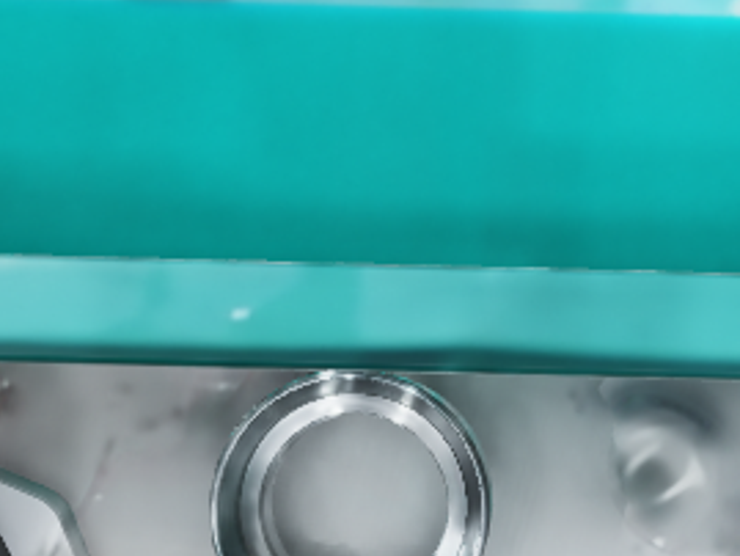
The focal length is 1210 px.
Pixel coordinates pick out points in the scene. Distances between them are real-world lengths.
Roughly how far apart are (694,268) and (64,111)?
0.614 ft

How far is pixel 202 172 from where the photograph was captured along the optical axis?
35.7 centimetres

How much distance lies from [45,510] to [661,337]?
0.699 feet

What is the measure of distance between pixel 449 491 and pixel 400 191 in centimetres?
8.8

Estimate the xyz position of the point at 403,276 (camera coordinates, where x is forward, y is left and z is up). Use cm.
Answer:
(22.0, -0.6, 0.0)

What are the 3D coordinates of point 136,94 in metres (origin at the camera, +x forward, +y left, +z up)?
(0.361, 0.067, 0.052)

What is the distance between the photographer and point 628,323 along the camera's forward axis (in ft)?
0.71

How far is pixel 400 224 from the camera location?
0.35 metres

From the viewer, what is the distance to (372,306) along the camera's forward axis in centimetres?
22.0

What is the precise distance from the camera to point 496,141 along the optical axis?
1.148ft

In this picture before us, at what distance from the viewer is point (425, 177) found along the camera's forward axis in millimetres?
351

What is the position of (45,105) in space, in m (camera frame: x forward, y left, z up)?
(0.363, 0.092, 0.049)

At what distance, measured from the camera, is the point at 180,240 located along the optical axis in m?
0.35

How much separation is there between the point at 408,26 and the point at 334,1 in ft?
0.07

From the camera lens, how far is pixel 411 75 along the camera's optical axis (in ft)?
1.16

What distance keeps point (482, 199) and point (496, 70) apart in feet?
0.12

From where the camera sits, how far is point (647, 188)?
1.130ft
